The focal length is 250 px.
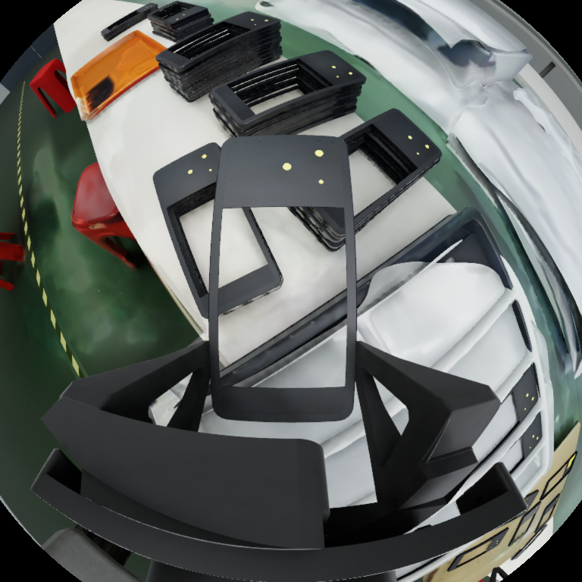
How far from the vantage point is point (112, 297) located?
0.938 m

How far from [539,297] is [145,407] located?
1.726 ft

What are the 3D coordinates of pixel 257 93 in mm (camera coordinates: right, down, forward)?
(-41, -239, 230)

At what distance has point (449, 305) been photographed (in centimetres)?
20.6

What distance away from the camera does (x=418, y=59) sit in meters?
0.232

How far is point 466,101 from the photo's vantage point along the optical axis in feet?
0.797

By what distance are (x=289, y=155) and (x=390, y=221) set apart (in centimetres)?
16.1

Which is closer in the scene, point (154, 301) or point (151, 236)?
point (151, 236)

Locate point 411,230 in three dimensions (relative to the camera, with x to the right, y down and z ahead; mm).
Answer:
(133, -66, 244)

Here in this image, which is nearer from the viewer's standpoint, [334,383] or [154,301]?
[334,383]

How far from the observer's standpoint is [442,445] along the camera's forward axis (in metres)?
0.048

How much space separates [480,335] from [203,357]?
0.245 meters

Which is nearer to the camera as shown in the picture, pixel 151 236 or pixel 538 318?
pixel 151 236

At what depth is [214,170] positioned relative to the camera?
20.7 centimetres

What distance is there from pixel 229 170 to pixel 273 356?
5.41 inches

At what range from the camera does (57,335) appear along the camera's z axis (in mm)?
914

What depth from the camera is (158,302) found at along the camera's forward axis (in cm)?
94.3
